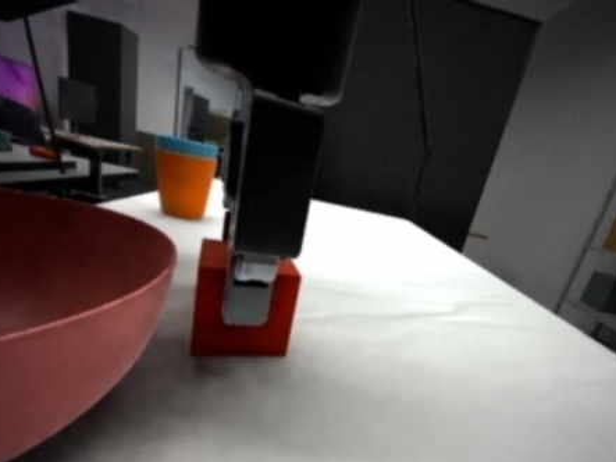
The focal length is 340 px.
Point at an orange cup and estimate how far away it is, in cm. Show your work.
Pixel: (175, 170)
Endpoints: (172, 218), (186, 154)
Apparent size = √((186 − 172)² + (218 − 154)²) = 66 px
True size ≈ 8.6 cm
Depth = focal length × true size ÷ apparent size = 340 × 8.6 ÷ 66 = 44.3 cm
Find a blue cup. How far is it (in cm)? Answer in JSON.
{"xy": [212, 155], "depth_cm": 44.6}
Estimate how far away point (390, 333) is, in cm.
26.9
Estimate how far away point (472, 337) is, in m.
0.297
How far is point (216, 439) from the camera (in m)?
0.139
